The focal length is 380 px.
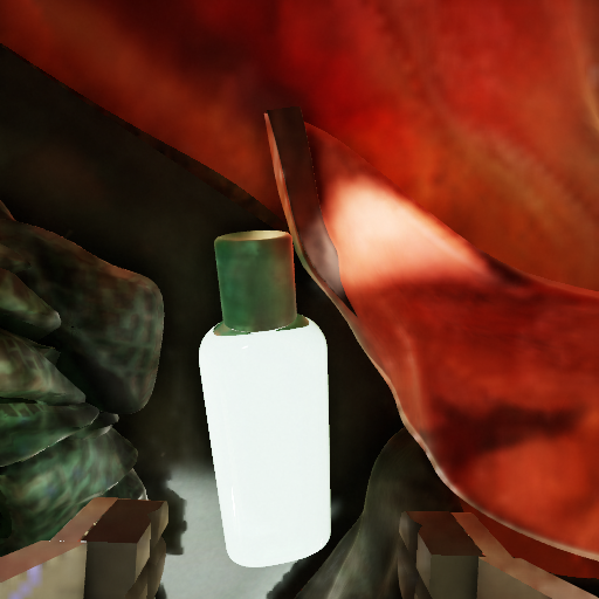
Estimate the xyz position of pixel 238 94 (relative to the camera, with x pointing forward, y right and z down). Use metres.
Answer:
(0.111, -0.018, -0.061)

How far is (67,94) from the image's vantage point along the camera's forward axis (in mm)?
102

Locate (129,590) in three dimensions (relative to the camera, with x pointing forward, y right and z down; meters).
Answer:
(0.065, -0.029, 0.050)

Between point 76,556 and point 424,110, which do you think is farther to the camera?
point 424,110

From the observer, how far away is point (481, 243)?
14.2 cm

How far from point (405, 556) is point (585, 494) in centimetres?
3.8

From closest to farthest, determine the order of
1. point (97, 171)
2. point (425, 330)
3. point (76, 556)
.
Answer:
point (76, 556) < point (425, 330) < point (97, 171)

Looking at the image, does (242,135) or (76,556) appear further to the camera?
(242,135)

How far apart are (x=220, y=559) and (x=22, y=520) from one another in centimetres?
9.6

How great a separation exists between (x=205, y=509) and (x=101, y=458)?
58mm

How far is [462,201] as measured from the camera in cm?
13.6

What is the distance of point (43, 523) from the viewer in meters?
0.087

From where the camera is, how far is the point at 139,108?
107mm

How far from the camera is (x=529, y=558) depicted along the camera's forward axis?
11.9 cm

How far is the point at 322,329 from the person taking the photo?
0.136 metres

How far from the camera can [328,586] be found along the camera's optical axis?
140 mm

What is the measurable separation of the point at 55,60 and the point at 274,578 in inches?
8.04
